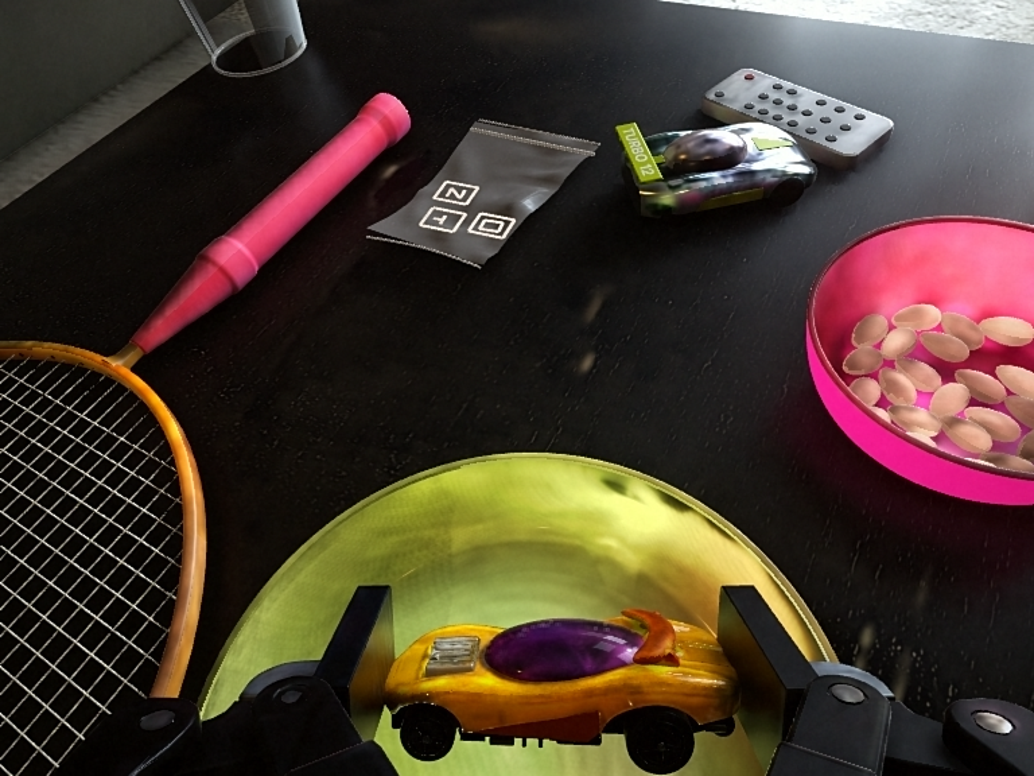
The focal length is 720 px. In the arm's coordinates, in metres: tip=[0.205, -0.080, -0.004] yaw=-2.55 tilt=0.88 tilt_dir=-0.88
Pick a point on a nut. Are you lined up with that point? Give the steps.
Nut: pixel (971, 433)
Spot straight below the gripper: (571, 701)
Error right in the image ≈ 0.149 m
Error up in the image ≈ 0.085 m
Image right, in the arm's axes = (cos(yaw), sin(yaw)) = (cos(-2.55), sin(-2.55)) = (-0.830, -0.558)
Image up, in the arm's axes = (-sin(yaw), cos(yaw)) = (0.558, -0.830)
Move = error right * image right + error up * image up = 0.149 * (-0.830, -0.558) + 0.085 * (0.558, -0.830) = (-0.076, -0.154) m
Target = tip + move = (0.205, -0.080) + (-0.076, -0.154) = (0.129, -0.234) m
Distance to move = sqrt((-0.076)^2 + (-0.154)^2) = 0.172 m
Lined up (within 0.02 m)? 0.172 >= 0.02, so no
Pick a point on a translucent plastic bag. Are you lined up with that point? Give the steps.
Translucent plastic bag: pixel (523, 165)
Spot straight below the gripper: (571, 701)
Error right in the image ≈ -0.014 m
Error up in the image ≈ 0.290 m
Image right, in the arm's axes = (cos(yaw), sin(yaw)) = (cos(-2.55), sin(-2.55)) = (-0.830, -0.558)
Image up, in the arm's axes = (-sin(yaw), cos(yaw)) = (0.558, -0.830)
Move = error right * image right + error up * image up = -0.014 * (-0.830, -0.558) + 0.290 * (0.558, -0.830) = (0.173, -0.233) m
Target = tip + move = (0.205, -0.080) + (0.173, -0.233) = (0.378, -0.313) m
Distance to move = sqrt(0.173^2 + (-0.233)^2) = 0.290 m
Lined up (within 0.02 m)? 0.290 >= 0.02, so no
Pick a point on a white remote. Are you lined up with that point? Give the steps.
White remote: pixel (819, 135)
Spot straight below the gripper: (571, 701)
Error right in the image ≈ 0.145 m
Error up in the image ≈ 0.280 m
Image right, in the arm's axes = (cos(yaw), sin(yaw)) = (cos(-2.55), sin(-2.55)) = (-0.830, -0.558)
Image up, in the arm's axes = (-sin(yaw), cos(yaw)) = (0.558, -0.830)
Move = error right * image right + error up * image up = 0.145 * (-0.830, -0.558) + 0.280 * (0.558, -0.830) = (0.036, -0.313) m
Target = tip + move = (0.205, -0.080) + (0.036, -0.313) = (0.241, -0.393) m
Distance to move = sqrt(0.036^2 + (-0.313)^2) = 0.315 m
Lined up (within 0.02 m)? 0.315 >= 0.02, so no
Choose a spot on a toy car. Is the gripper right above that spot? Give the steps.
Toy car: pixel (673, 187)
Spot straight below the gripper: (571, 701)
Error right in the image ≈ 0.061 m
Error up in the image ≈ 0.229 m
Image right, in the arm's axes = (cos(yaw), sin(yaw)) = (cos(-2.55), sin(-2.55)) = (-0.830, -0.558)
Image up, in the arm's axes = (-sin(yaw), cos(yaw)) = (0.558, -0.830)
Move = error right * image right + error up * image up = 0.061 * (-0.830, -0.558) + 0.229 * (0.558, -0.830) = (0.077, -0.224) m
Target = tip + move = (0.205, -0.080) + (0.077, -0.224) = (0.282, -0.304) m
Distance to move = sqrt(0.077^2 + (-0.224)^2) = 0.237 m
Lined up (within 0.02 m)? 0.237 >= 0.02, so no
